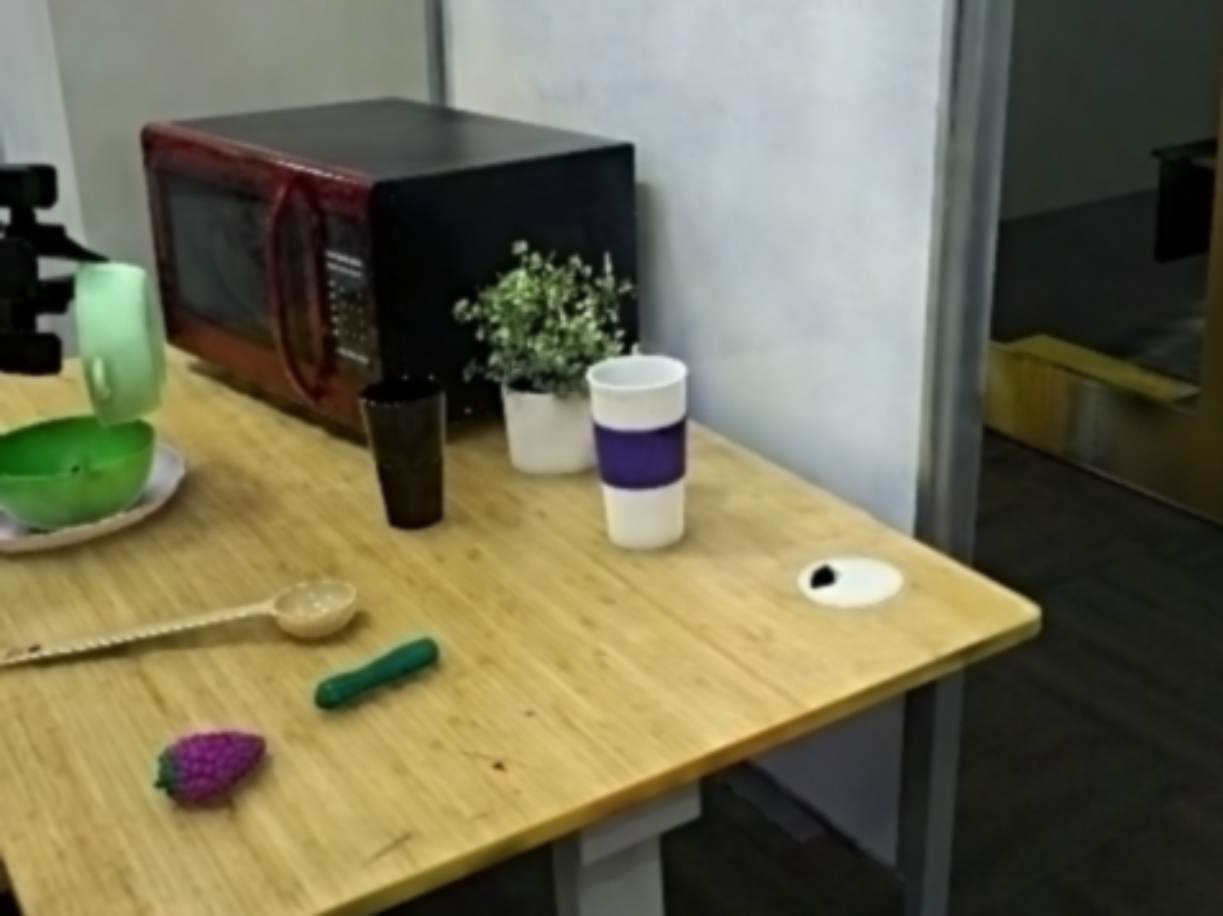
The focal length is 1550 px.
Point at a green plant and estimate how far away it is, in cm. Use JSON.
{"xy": [538, 433], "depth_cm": 154.5}
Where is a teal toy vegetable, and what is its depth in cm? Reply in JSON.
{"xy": [402, 669], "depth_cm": 118.7}
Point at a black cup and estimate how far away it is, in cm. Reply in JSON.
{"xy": [418, 454], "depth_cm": 141.7}
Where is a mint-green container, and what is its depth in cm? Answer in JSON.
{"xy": [116, 315], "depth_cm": 139.0}
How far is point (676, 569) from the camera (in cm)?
136.7
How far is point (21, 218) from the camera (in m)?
1.376
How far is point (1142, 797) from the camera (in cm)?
242.4
